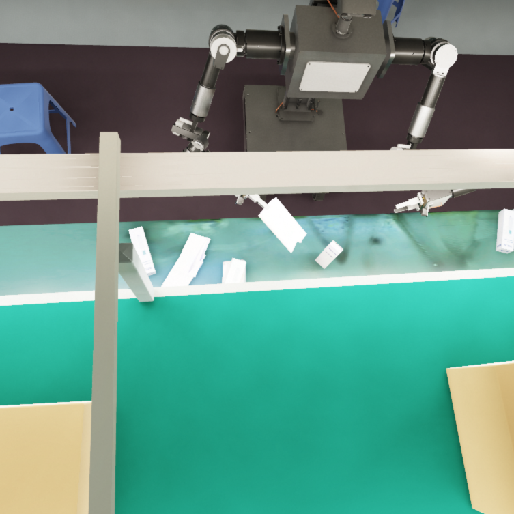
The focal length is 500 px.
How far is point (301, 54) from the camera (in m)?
1.645
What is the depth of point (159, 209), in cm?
266.7
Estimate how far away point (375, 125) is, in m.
3.028
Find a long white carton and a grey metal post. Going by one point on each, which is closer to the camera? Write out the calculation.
Long white carton: at (509, 225), depth ≈ 206.4 cm
Grey metal post: at (138, 283), depth ≈ 113.0 cm
Depths: 113.0 < 206.4
Closer: grey metal post
